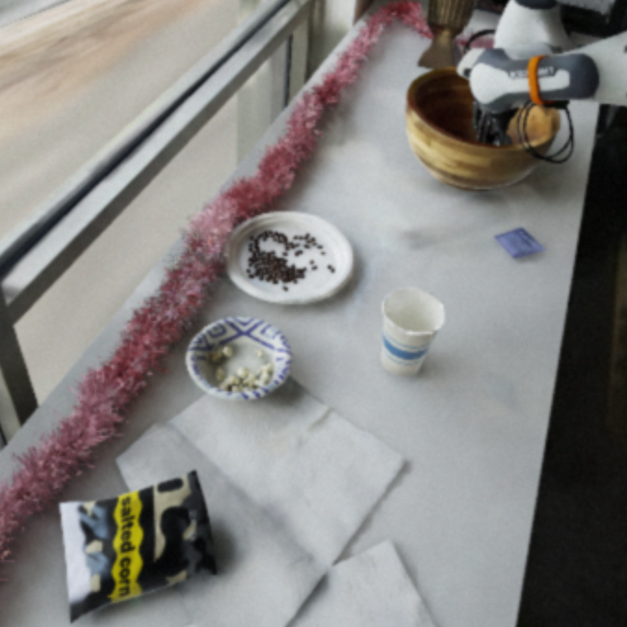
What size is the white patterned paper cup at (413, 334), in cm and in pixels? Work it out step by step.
Physical size ≈ 13.0 cm
Edge pixels: (413, 287), (413, 374)
Apparent size = 374 − 287 = 87 px
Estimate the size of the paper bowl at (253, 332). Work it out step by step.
Physical size ≈ 15.1 cm
Edge pixels: (185, 358), (292, 358)
Apparent size = 292 − 185 = 107 px
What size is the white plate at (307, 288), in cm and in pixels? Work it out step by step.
Physical size ≈ 21.7 cm
Edge pixels: (226, 257), (355, 257)
Apparent size = 355 − 226 = 129 px
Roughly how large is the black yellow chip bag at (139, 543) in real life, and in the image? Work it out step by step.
Physical size ≈ 16.0 cm
Edge pixels: (67, 562), (211, 526)
Apparent size = √((211 − 67)² + (562 − 526)²) = 148 px
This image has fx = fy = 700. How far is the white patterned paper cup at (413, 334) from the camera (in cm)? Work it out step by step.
Depth = focal length × physical size / apparent size = 700 × 13.0 / 87 = 104.6 cm
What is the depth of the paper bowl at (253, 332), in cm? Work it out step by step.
Depth = focal length × physical size / apparent size = 700 × 15.1 / 107 = 98.8 cm
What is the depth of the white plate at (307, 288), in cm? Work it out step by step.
Depth = focal length × physical size / apparent size = 700 × 21.7 / 129 = 117.8 cm
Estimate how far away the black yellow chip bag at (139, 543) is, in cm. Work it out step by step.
Depth = focal length × physical size / apparent size = 700 × 16.0 / 148 = 75.7 cm
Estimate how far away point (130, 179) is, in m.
1.249
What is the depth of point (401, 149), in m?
1.481
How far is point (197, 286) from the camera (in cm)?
108.0
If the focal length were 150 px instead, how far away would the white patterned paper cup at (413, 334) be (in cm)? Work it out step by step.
Depth = focal length × physical size / apparent size = 150 × 13.0 / 87 = 22.4 cm
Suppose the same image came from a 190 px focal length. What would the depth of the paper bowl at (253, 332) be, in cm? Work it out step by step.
Depth = focal length × physical size / apparent size = 190 × 15.1 / 107 = 26.8 cm
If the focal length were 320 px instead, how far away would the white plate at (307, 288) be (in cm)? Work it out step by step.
Depth = focal length × physical size / apparent size = 320 × 21.7 / 129 = 53.8 cm
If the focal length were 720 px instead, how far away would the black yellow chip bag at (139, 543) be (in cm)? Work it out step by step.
Depth = focal length × physical size / apparent size = 720 × 16.0 / 148 = 77.8 cm
